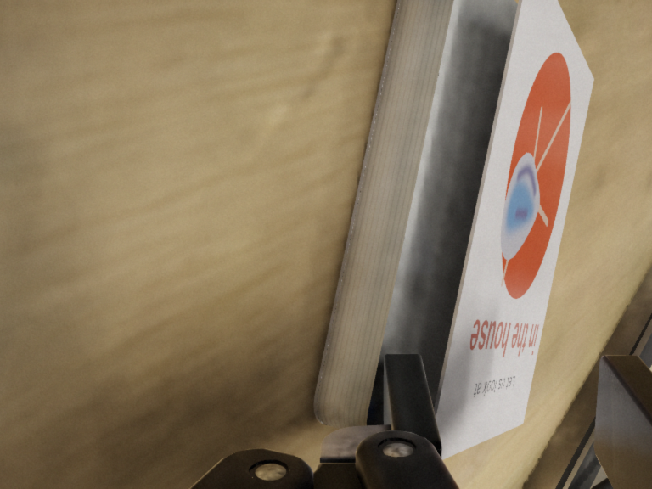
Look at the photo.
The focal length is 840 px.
depth of pixel (57, 98)
=> about 11.4 centimeters
Is pixel (480, 54) or is pixel (651, 160) the farther one from the camera?
=> pixel (651, 160)
how far away is pixel (504, 190) from the camera in this shot
=> about 17.4 centimeters
how far away is pixel (109, 317) from the camera in this shot
=> about 12.8 centimeters
What's the distance to pixel (154, 210) from the camera position?
=> about 13.1 centimeters
